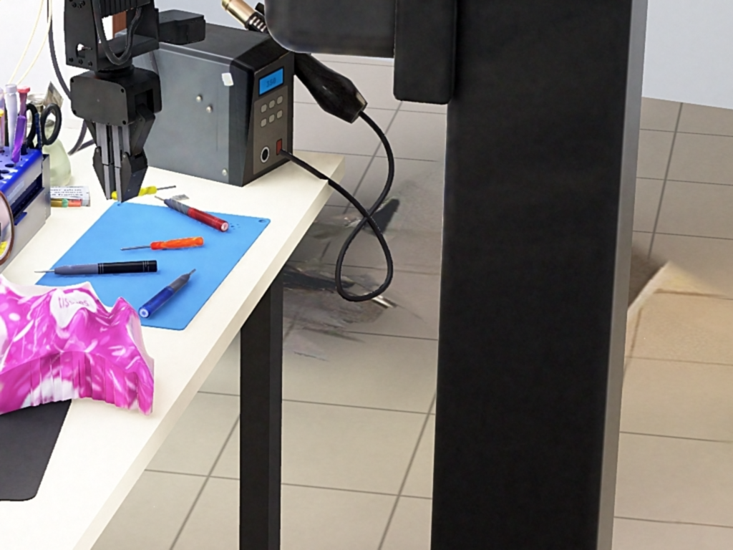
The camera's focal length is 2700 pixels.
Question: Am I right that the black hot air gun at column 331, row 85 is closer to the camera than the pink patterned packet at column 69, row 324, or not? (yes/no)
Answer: No.

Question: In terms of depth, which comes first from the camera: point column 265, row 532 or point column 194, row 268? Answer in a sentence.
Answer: I'd say point column 194, row 268.

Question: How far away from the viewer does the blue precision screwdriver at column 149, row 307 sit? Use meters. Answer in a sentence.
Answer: It's 2.82m away.

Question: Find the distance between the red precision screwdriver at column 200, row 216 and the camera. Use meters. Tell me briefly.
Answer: Depth: 3.07m.

